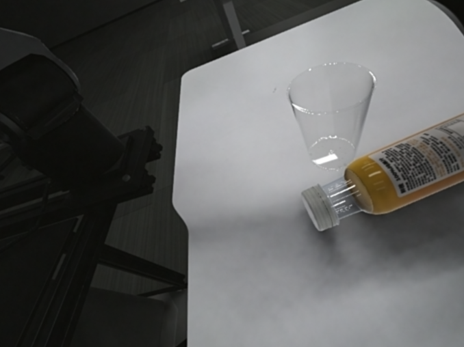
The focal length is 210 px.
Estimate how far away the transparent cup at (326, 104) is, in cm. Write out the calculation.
Physical span ≈ 10.8 cm
Opposite edges: (310, 161), (339, 62)
Span in pixels = √((339 − 310)² + (161 − 62)²) = 103 px
Distance from the camera = focal length × physical span ÷ span in pixels = 210 × 10.8 ÷ 103 = 22.0 cm
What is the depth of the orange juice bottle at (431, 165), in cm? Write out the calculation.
Physical span ≈ 5.1 cm
Opposite edges: (417, 132), (441, 189)
Span in pixels = √((441 − 417)² + (189 − 132)²) = 62 px
Distance from the camera = focal length × physical span ÷ span in pixels = 210 × 5.1 ÷ 62 = 17.3 cm
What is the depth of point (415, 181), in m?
0.167
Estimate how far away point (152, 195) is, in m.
1.356
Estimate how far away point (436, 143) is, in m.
0.173
